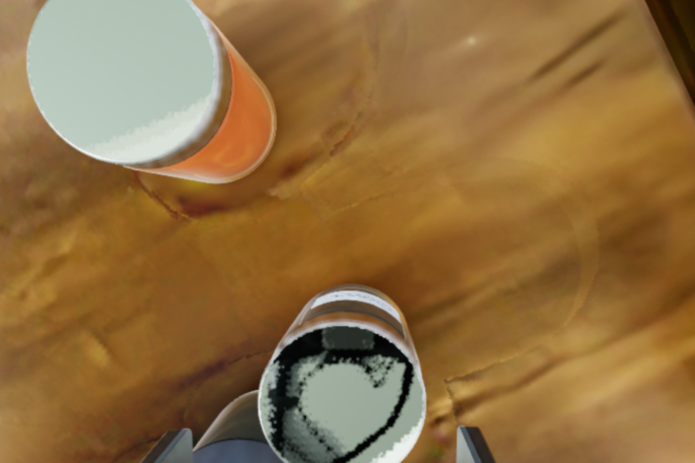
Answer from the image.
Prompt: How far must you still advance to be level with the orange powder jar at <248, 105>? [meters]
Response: 0.057 m

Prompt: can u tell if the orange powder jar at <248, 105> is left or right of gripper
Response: Left

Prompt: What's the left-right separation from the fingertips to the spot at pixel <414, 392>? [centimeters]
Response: 3.4 cm right

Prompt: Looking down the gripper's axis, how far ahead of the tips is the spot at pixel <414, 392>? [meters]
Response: 0.024 m

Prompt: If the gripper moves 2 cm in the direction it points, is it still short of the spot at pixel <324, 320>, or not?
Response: Yes

